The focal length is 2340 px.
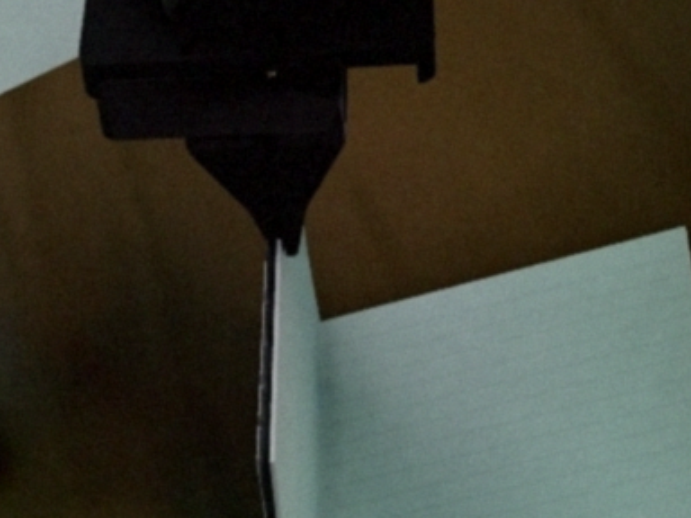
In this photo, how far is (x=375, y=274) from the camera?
0.94m

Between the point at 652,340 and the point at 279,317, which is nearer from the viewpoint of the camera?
the point at 279,317

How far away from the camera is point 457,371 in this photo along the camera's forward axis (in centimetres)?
87.6

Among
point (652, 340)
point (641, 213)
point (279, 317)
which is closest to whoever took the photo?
point (279, 317)

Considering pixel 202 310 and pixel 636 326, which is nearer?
pixel 636 326

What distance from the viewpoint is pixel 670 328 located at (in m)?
0.85

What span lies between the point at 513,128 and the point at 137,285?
6.75 inches

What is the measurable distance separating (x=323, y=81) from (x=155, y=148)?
382 millimetres

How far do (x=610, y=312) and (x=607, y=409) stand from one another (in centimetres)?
4.9

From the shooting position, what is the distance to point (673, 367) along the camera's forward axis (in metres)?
0.84

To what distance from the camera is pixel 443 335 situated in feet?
2.93

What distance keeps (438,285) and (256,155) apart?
0.24 meters

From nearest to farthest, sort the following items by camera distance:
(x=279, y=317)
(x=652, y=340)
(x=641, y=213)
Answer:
(x=279, y=317), (x=652, y=340), (x=641, y=213)

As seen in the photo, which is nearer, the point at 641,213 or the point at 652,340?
the point at 652,340

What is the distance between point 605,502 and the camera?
805mm

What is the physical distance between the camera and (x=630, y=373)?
0.84 m

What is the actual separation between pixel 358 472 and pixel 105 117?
0.23 metres

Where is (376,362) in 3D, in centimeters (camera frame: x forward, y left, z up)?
(89.5, -1.2, -4.0)

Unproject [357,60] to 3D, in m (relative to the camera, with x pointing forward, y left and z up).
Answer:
(0.665, -0.003, 0.056)

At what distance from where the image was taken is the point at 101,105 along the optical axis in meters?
0.68

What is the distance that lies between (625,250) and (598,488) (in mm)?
117

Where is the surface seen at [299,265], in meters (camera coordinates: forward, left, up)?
(0.849, 0.017, -0.002)

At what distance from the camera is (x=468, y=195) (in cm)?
95.4
